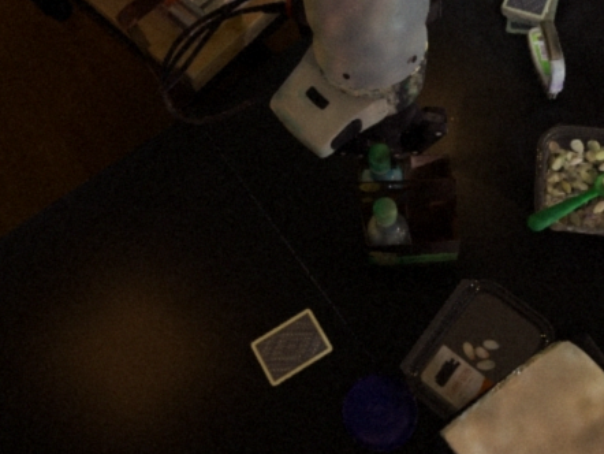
what is distance of the green spoon at (533, 223) to the camera
Give it in cm. Tell me briefly.
Answer: It's about 75.0 cm away.
Nearer to camera: point (103, 389), or point (533, 375)? Tell me briefly.
Answer: Point (533, 375) is closer to the camera.
What's the range from the camera to point (241, 155), in cm? Tell me briefly.
Answer: It's roughly 93.6 cm from the lens.
